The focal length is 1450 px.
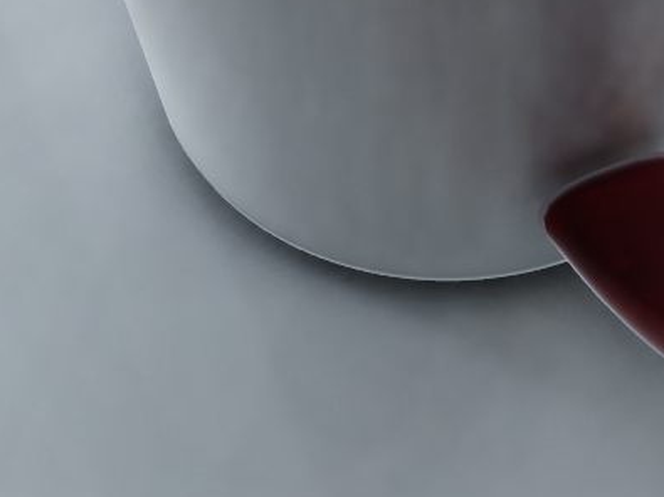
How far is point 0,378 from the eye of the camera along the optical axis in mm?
160

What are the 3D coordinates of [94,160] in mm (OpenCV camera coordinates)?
(-29, -11, 175)

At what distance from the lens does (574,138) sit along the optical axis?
13.7cm

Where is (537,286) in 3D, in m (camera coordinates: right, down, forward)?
(0.023, 0.004, 0.161)

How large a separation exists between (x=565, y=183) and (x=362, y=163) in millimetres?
21

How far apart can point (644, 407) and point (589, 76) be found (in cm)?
4.1

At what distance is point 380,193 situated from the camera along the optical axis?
0.145m

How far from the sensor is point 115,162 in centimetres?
17.5

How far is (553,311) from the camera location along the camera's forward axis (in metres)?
0.159

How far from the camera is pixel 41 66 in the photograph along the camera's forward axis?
184 millimetres

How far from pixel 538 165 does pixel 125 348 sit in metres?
0.051

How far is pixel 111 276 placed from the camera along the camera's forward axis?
6.54 inches

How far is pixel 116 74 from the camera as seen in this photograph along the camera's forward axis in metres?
0.182

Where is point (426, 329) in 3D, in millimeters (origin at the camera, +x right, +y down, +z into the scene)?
(10, 9, 159)

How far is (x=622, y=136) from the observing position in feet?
0.461
